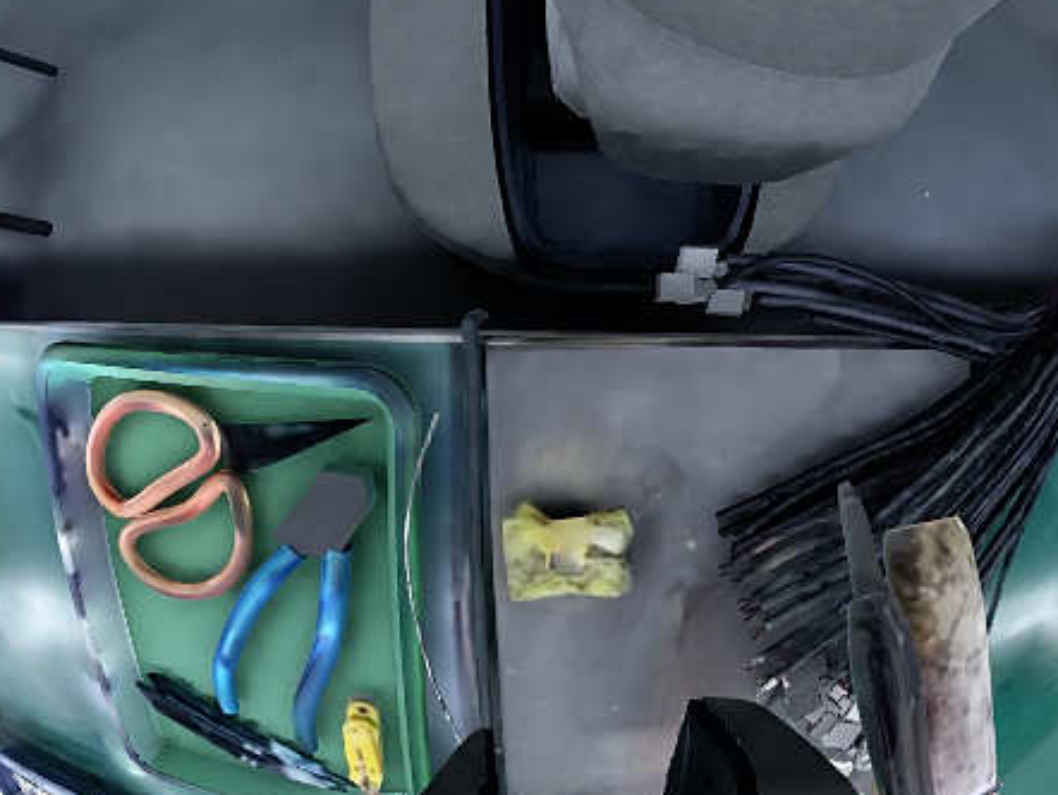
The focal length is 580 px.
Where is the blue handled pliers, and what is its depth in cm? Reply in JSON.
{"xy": [341, 487], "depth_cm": 18.0}
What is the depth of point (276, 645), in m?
0.197
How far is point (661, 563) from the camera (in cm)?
19.6
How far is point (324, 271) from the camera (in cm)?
93.0
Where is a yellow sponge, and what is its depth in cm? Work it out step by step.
Location: (534, 549)
Endpoints: (505, 551), (631, 551)
Span in the image = 631 - 505 = 126 px
Actual span: about 4.2 cm
Distance from the camera = focal length * actual span / span in the image = 580 * 4.2 / 126 = 19.3 cm
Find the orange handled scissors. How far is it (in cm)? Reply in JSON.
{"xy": [295, 439], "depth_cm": 18.5}
